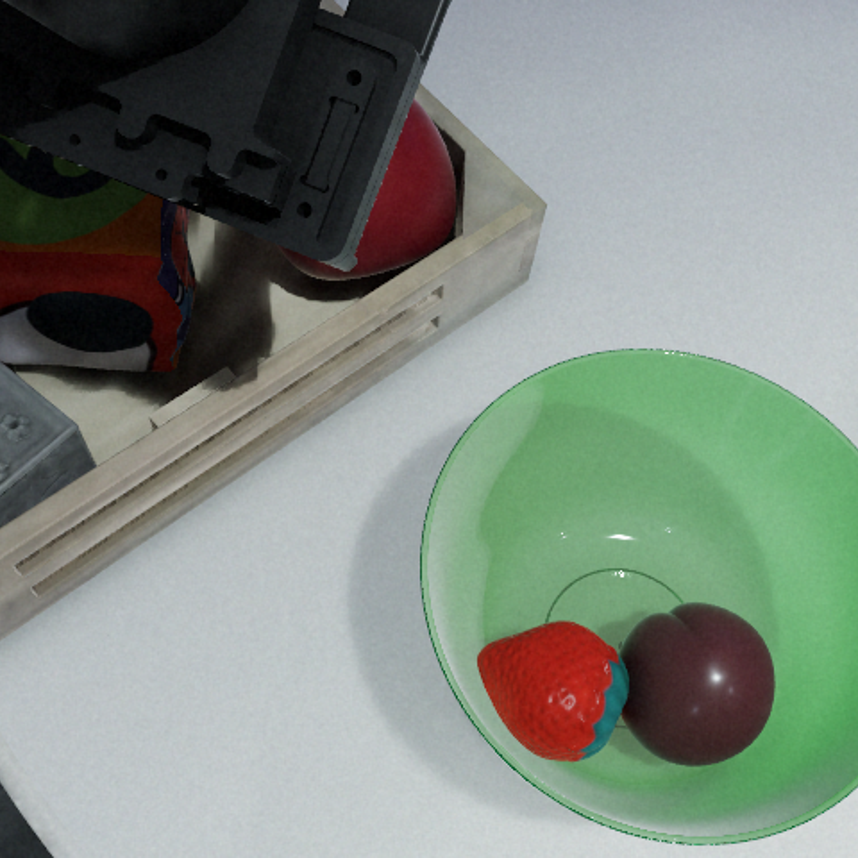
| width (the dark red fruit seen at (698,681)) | 4.8 cm |
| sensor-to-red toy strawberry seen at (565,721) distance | 32.6 cm |
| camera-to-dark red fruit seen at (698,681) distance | 33.0 cm |
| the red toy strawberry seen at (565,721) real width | 4.3 cm |
